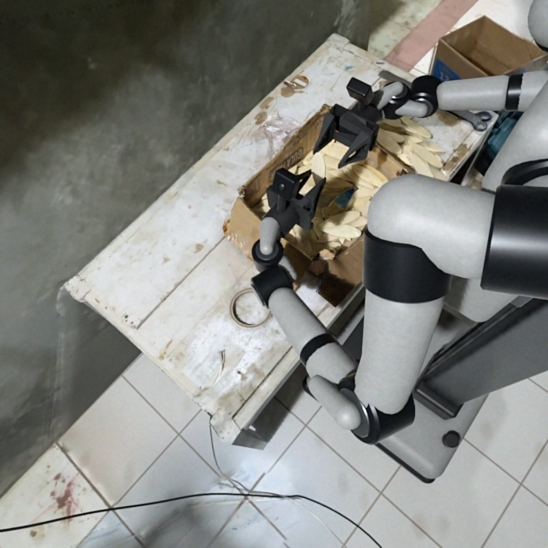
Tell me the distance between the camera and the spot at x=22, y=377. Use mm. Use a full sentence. Seen from the camera, the spot at x=22, y=377 lies at a depth of 1164 millimetres.
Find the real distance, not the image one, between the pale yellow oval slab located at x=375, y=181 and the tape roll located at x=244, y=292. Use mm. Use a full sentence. The pale yellow oval slab located at x=375, y=181 and the tape roll located at x=244, y=292 sit about 431 millimetres from each other.
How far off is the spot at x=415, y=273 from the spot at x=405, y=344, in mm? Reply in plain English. Straight-line distance, the spot at x=405, y=344 to the spot at x=415, y=273: 87 millimetres.
